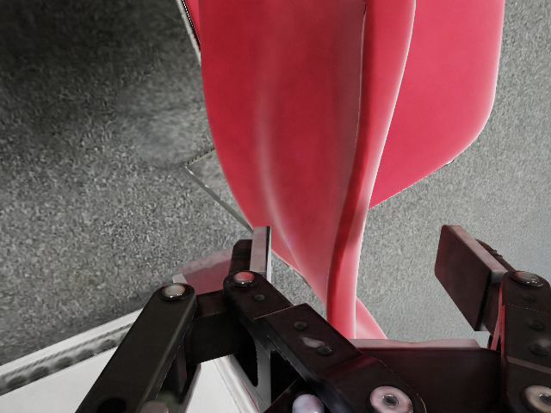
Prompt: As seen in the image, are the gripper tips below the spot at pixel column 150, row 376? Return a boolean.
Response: False.

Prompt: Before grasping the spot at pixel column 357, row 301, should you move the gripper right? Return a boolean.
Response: true

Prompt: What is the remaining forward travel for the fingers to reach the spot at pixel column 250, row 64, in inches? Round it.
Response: I'd say 7 in.

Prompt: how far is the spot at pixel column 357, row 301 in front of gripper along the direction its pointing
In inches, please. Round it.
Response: The spot at pixel column 357, row 301 is 10 in ahead.

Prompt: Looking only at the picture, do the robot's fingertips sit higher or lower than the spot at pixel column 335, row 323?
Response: In the picture, the robot's fingertips appear higher than the spot at pixel column 335, row 323.

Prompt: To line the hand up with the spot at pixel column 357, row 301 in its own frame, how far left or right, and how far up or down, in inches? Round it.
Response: It's 2 in right and 8 in down.

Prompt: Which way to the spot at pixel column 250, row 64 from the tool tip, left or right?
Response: That's left.

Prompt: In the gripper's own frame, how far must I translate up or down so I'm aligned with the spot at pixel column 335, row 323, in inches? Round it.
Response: It's 2 in down.

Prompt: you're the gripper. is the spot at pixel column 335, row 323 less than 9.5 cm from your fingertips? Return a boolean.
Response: true

